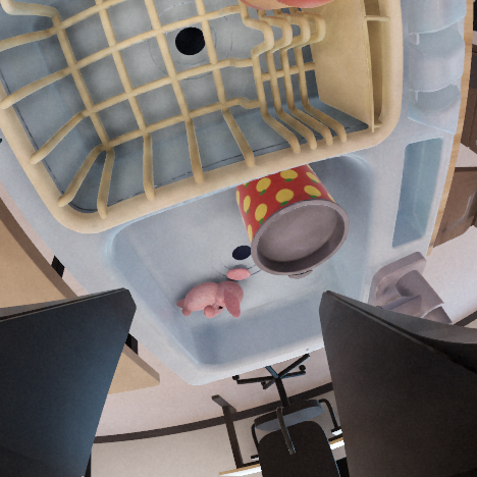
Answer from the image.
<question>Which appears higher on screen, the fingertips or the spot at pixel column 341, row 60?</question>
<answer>the spot at pixel column 341, row 60</answer>
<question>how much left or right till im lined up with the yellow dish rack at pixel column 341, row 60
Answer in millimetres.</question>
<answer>right by 55 mm</answer>
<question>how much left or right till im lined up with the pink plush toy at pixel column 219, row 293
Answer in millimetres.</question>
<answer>left by 23 mm</answer>
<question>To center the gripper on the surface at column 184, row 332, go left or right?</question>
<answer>left</answer>
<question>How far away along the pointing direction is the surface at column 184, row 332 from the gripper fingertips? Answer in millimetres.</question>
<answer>86 mm</answer>
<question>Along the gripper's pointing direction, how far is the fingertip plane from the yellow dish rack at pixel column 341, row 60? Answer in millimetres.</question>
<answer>87 mm</answer>
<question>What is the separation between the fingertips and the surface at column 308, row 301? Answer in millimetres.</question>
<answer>234 mm</answer>
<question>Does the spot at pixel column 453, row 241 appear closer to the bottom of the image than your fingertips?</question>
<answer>no</answer>
